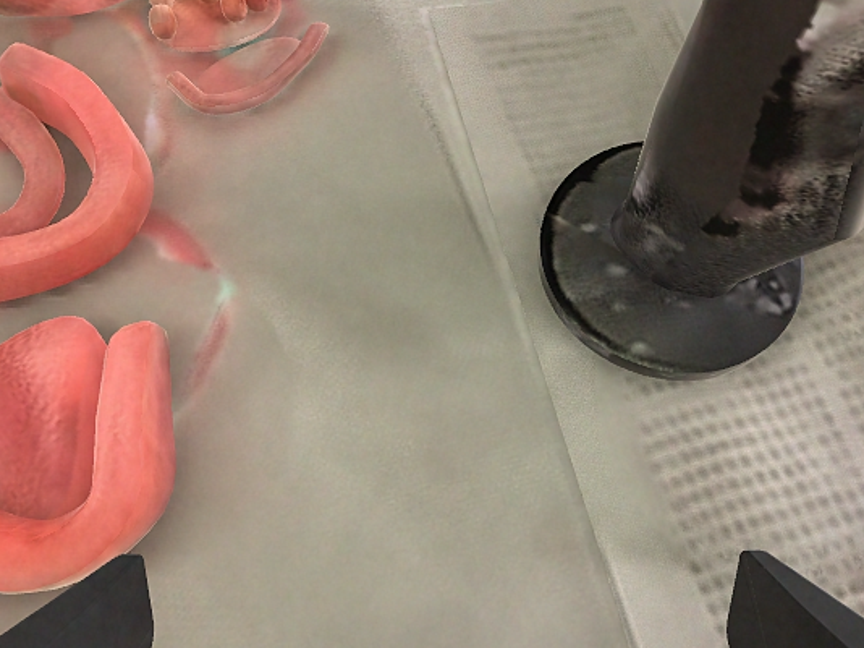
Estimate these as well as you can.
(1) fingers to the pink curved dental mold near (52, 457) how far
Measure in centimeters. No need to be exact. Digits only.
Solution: 10
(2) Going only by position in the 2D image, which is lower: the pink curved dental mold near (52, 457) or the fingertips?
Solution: The fingertips.
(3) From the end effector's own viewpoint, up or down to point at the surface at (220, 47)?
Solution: up
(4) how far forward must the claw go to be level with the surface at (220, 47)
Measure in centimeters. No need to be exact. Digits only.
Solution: 15
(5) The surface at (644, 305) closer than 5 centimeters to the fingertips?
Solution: No.
